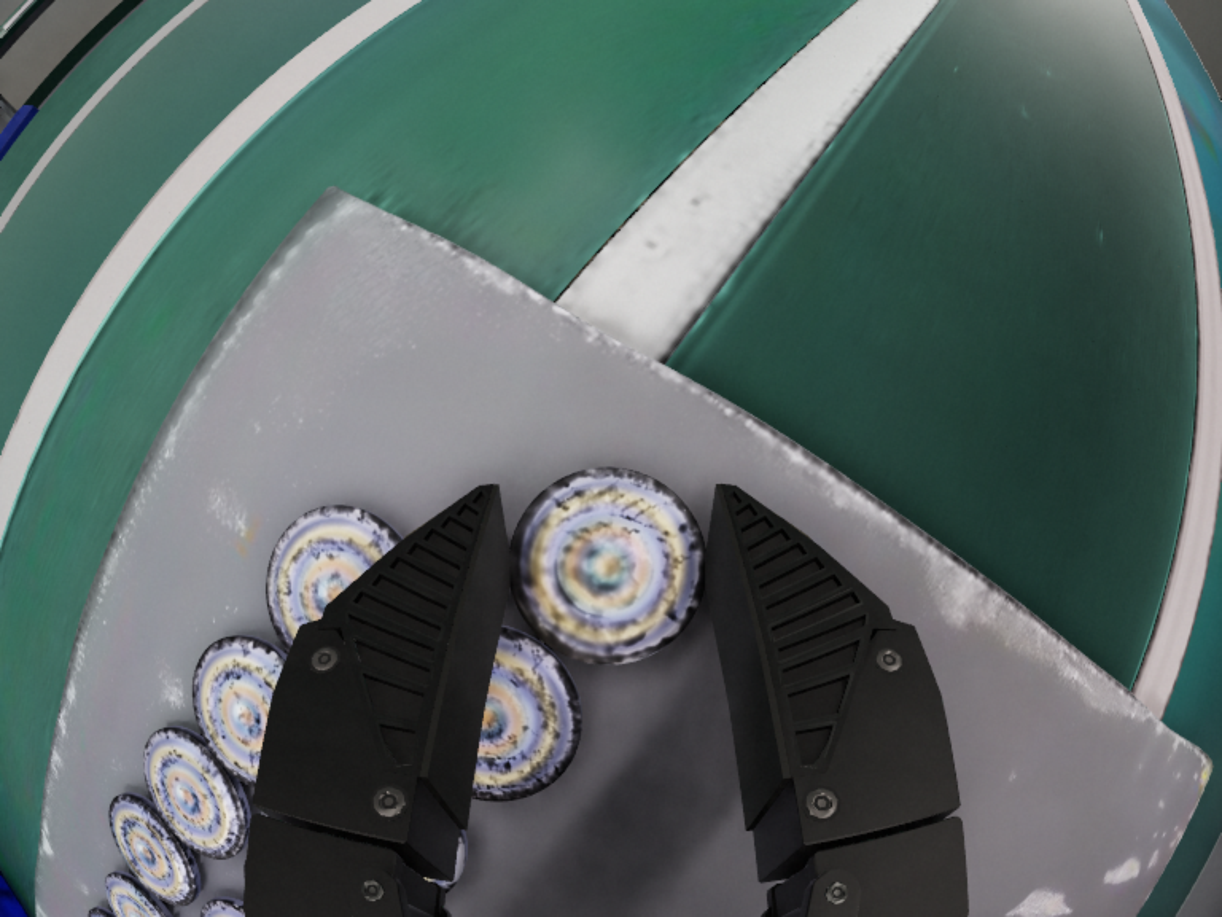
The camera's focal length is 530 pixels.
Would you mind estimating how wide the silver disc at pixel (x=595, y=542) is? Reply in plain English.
Around 4.6 centimeters, I'd say.

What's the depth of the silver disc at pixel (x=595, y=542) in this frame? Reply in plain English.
Close to 12.2 centimeters.

